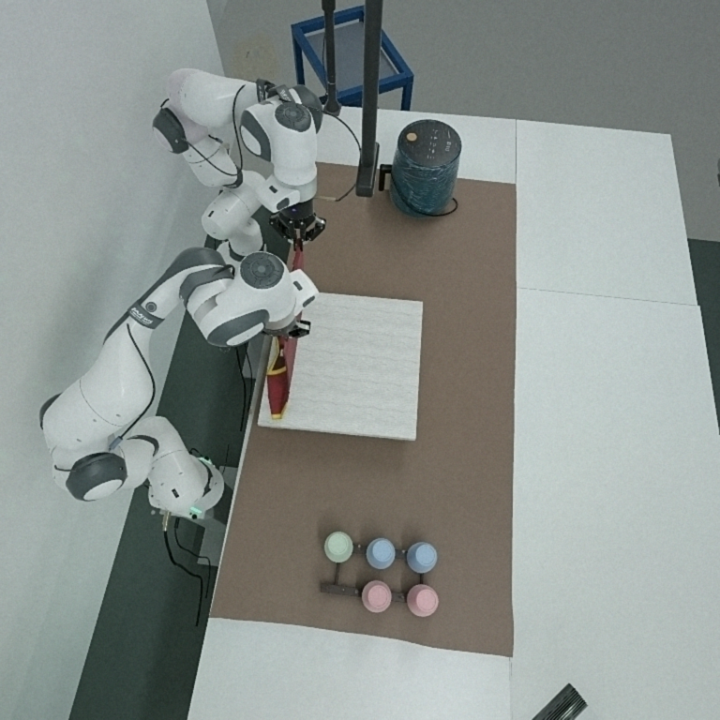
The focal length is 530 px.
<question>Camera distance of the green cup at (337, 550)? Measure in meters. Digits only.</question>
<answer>1.35</answer>
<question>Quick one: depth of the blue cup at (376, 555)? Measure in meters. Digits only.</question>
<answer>1.34</answer>
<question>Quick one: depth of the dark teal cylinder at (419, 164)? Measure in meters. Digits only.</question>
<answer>1.70</answer>
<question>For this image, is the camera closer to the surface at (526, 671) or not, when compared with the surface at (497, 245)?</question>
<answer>yes</answer>
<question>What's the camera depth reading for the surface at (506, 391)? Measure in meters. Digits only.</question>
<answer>1.66</answer>
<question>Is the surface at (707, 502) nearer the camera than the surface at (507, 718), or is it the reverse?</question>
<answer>surface at (507, 718)</answer>
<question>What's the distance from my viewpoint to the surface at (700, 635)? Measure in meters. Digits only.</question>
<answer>1.40</answer>
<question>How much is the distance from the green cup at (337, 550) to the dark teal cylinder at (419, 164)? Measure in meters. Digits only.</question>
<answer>1.20</answer>
